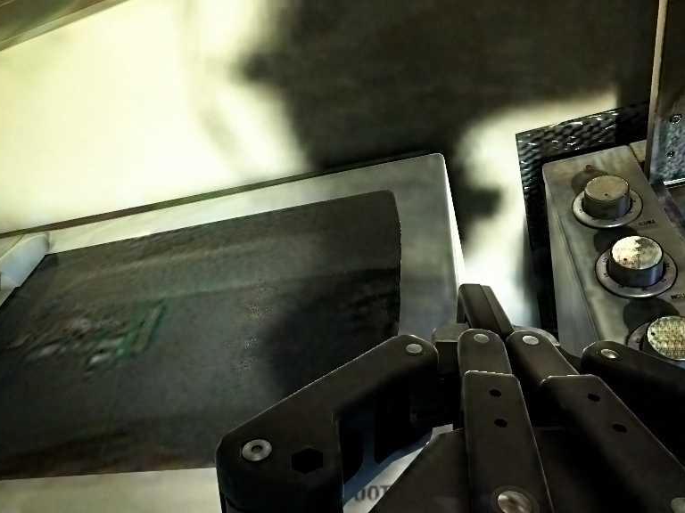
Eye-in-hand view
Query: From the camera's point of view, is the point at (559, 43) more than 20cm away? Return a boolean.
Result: true
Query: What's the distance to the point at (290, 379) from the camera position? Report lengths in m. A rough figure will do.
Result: 0.28
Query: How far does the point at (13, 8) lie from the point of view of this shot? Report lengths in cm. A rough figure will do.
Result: 56
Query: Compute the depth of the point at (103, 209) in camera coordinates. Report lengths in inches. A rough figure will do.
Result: 20
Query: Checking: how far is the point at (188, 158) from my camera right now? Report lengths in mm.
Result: 452
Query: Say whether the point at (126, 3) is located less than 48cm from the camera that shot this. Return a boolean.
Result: true
